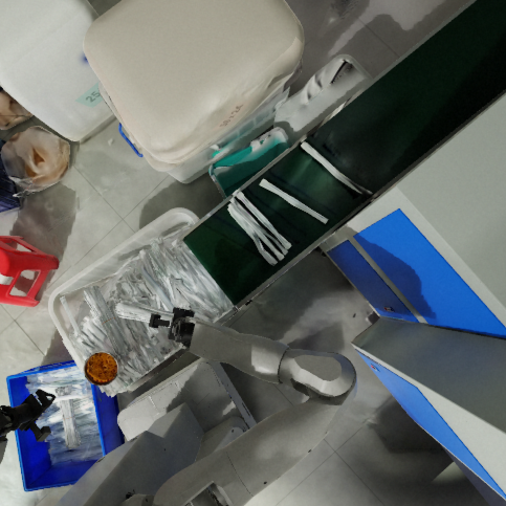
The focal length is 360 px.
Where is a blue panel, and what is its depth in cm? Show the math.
Location: (386, 308)
Opposite edges: (337, 246), (400, 319)
Apparent size = √((400 - 337)² + (319 - 246)²) = 96 px
Actual size ≈ 37.2 cm
Distance = focal length × actual size / apparent size = 360 × 37.2 / 96 = 139.5 cm
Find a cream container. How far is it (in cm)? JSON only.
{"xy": [198, 34], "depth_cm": 120.8}
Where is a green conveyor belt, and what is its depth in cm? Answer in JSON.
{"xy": [435, 81], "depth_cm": 133.5}
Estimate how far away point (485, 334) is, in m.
0.874
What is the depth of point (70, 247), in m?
1.903
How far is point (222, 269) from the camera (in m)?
1.360
